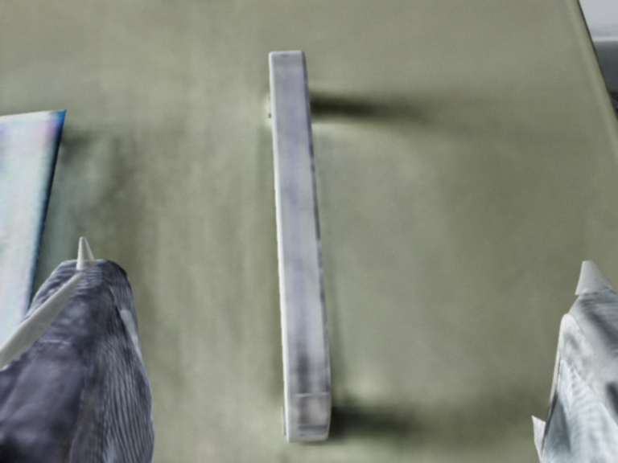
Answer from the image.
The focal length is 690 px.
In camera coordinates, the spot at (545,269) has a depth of 17 cm.
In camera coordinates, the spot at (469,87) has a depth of 20 cm.
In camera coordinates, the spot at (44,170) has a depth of 17 cm.
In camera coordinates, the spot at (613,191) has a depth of 18 cm.
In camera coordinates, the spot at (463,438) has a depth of 15 cm.
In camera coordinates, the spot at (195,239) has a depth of 17 cm.
